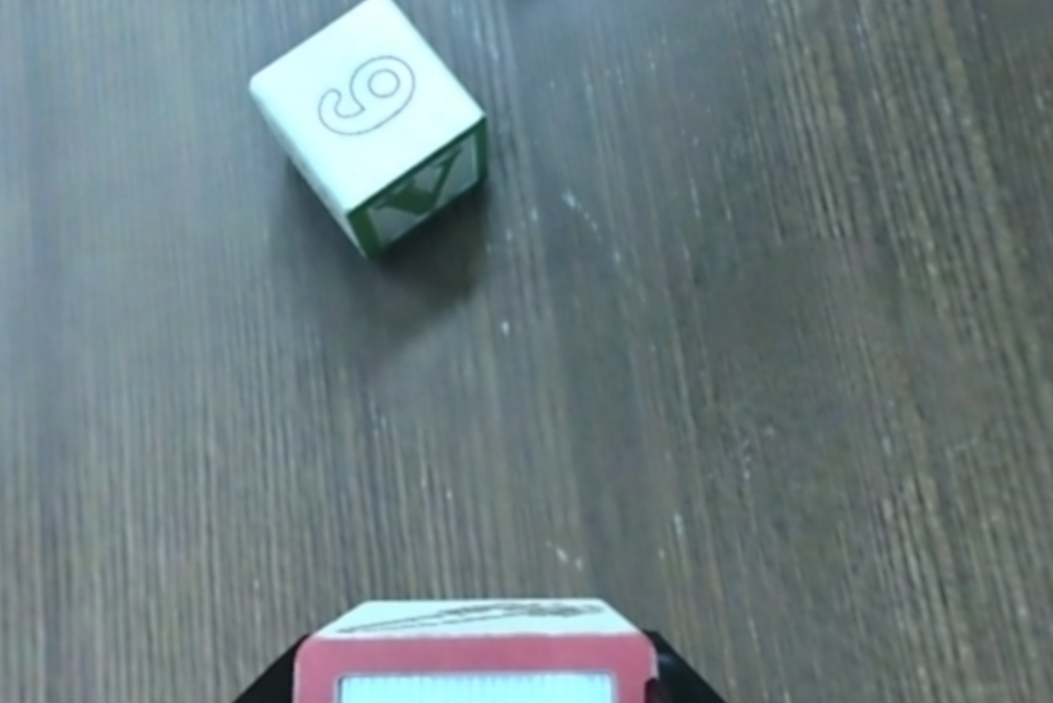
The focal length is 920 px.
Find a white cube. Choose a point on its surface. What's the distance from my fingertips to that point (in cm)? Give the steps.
Where the fingertips would meet: pixel (481, 675), depth ≈ 9.6 cm
White cube: pixel (364, 106), depth ≈ 15.7 cm
Ahead = object depth - fingertip depth = 15.7 - 9.6 = 6.1 cm
Right of the fingertips ≈ -2.1 cm
Down from the fingertips ≈ -7.4 cm
Straight-line distance = sqrt(ahead^2 + right^2 + down^2) = sqrt(6.1^2 + (-2.1)^2 + (-7.4)^2) = 9.8 cm
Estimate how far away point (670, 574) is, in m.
0.170
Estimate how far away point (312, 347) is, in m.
0.179
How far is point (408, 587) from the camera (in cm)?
17.0
